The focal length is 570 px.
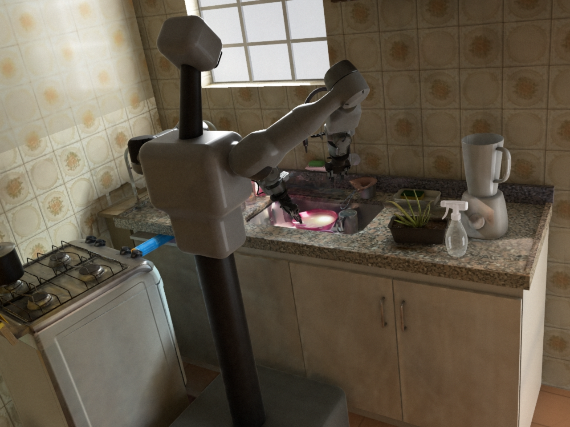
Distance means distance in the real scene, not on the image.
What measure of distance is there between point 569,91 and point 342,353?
126.0 cm

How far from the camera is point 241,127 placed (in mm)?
2724

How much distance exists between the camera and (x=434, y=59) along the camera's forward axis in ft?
6.972

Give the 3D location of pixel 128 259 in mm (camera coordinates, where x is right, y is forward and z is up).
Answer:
(-590, 2158, -173)

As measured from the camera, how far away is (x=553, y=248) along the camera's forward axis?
218.8 centimetres

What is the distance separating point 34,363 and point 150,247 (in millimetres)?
659

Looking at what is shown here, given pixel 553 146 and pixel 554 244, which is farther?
pixel 554 244

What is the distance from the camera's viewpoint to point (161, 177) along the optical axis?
172.5cm

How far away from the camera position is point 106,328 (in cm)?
202.7

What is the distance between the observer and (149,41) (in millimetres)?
2797

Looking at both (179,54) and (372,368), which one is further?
(372,368)

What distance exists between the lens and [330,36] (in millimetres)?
2300

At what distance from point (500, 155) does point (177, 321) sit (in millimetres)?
1661

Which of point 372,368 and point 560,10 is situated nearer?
point 560,10

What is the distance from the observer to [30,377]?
2024 millimetres

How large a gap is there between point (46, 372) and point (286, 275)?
3.003 feet

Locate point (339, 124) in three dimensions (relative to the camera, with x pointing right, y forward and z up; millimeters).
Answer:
(166, 1725, 270)
